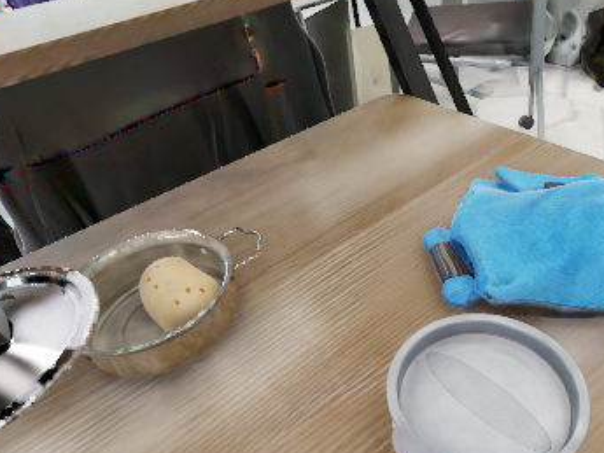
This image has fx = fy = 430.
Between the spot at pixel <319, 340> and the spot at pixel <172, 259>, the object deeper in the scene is the spot at pixel <172, 259>.
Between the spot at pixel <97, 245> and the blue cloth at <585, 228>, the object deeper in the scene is the spot at pixel <97, 245>.
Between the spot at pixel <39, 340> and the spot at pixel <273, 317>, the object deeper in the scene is the spot at pixel <273, 317>.
